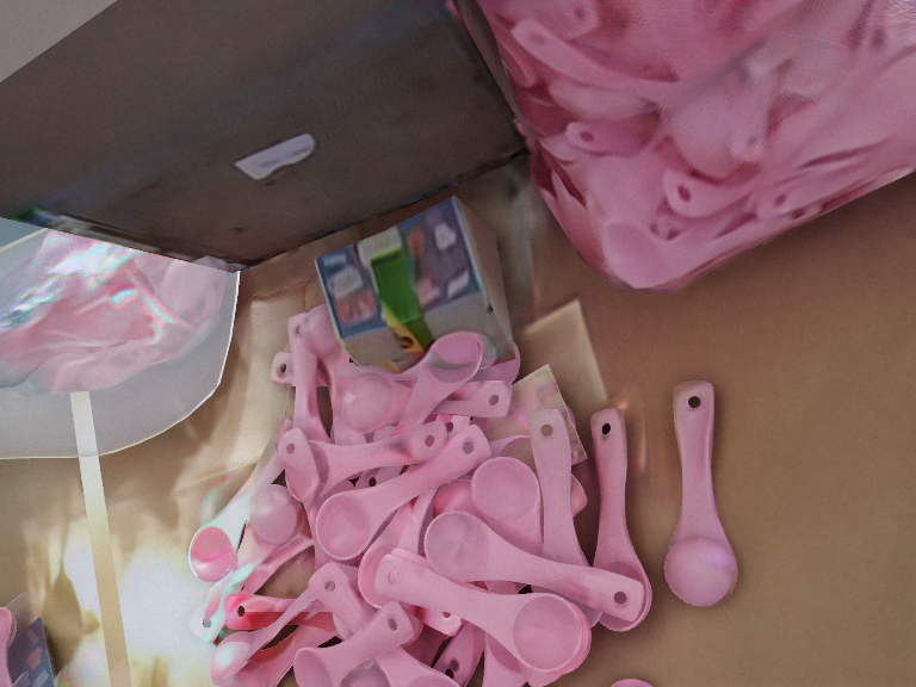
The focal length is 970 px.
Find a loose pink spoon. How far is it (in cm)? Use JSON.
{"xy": [370, 396], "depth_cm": 56.3}
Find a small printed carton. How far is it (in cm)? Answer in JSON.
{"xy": [453, 283], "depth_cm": 51.9}
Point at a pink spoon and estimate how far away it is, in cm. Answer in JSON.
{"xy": [525, 632], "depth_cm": 48.3}
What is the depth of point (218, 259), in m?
0.56
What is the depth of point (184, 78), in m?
0.39
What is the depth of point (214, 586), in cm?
60.4
